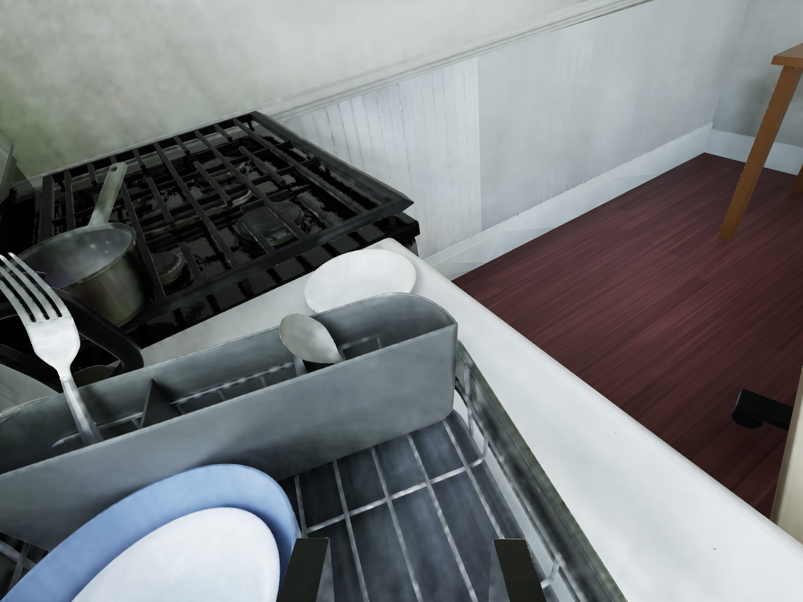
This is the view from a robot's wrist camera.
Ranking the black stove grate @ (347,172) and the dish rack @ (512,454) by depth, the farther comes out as the black stove grate.
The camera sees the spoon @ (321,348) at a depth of 30 cm.
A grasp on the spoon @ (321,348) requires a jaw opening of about 3 cm.
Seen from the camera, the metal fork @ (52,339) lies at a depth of 27 cm.
